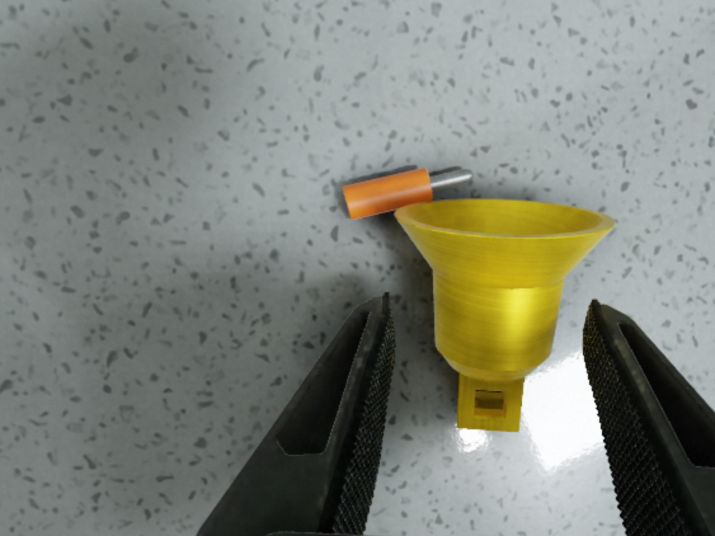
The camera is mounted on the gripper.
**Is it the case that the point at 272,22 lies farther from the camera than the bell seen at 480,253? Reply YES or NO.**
YES

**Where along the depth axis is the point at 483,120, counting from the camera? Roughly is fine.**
5 inches

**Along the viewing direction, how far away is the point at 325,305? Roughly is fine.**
6 inches

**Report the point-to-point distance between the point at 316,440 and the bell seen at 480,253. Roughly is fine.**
2 inches

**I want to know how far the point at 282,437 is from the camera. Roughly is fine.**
3 inches

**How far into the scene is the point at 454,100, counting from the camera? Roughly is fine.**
6 inches

